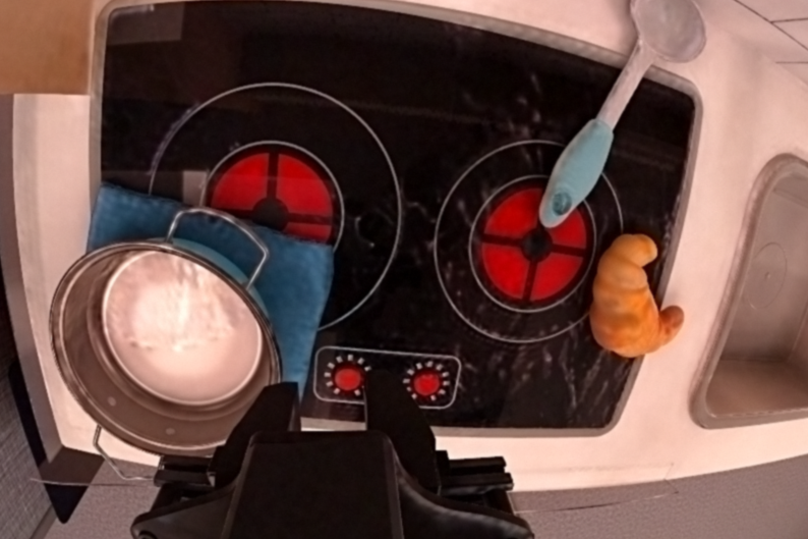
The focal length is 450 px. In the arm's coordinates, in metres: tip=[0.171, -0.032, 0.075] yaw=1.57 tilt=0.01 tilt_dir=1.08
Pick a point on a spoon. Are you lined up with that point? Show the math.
Spoon: at (680, 40)
Spot straight below the gripper: (335, 346)
Error right in the image ≈ 0.157 m
Error up in the image ≈ 0.149 m
Image right, in the arm's axes = (cos(yaw), sin(yaw)) = (cos(1.57), sin(1.57)) = (0.001, 1.000)
Image up, in the arm's axes = (-sin(yaw), cos(yaw)) = (-1.000, 0.001)
Move = error right × image right + error up × image up = 0.157 × (0.001, 1.000) + 0.149 × (-1.000, 0.001) = (-0.149, 0.157) m
Goal = tip + move = (0.171, -0.032) + (-0.149, 0.157) = (0.022, 0.125) m
Distance to move = √((-0.149)² + 0.157²) = 0.216 m
Lined up (within 0.02 m)? 0.216 ≥ 0.02, so no
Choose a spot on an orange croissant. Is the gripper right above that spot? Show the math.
Orange croissant: at (619, 286)
Spot straight below the gripper: (335, 346)
Error right in the image ≈ 0.122 m
Error up in the image ≈ 0.034 m
Image right, in the arm's axes = (cos(yaw), sin(yaw)) = (cos(1.57), sin(1.57)) = (0.001, 1.000)
Image up, in the arm's axes = (-sin(yaw), cos(yaw)) = (-1.000, 0.001)
Move = error right × image right + error up × image up = 0.122 × (0.001, 1.000) + 0.034 × (-1.000, 0.001) = (-0.034, 0.122) m
Goal = tip + move = (0.171, -0.032) + (-0.034, 0.122) = (0.137, 0.090) m
Distance to move = √((-0.034)² + 0.122²) = 0.127 m
Lined up (within 0.02 m)? 0.127 ≥ 0.02, so no
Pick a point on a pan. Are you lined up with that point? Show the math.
Pan: at (148, 324)
Spot straight below the gripper: (335, 346)
Error right in the image ≈ -0.084 m
Error up in the image ≈ 0.014 m
Image right, in the arm's axes = (cos(yaw), sin(yaw)) = (cos(1.57), sin(1.57)) = (0.001, 1.000)
Image up, in the arm's axes = (-sin(yaw), cos(yaw)) = (-1.000, 0.001)
Move = error right × image right + error up × image up = -0.084 × (0.001, 1.000) + 0.014 × (-1.000, 0.001) = (-0.014, -0.084) m
Goal = tip + move = (0.171, -0.032) + (-0.014, -0.084) = (0.157, -0.116) m
Distance to move = √((-0.014)² + (-0.084)²) = 0.085 m
Lined up (within 0.02 m)? 0.085 ≥ 0.02, so no
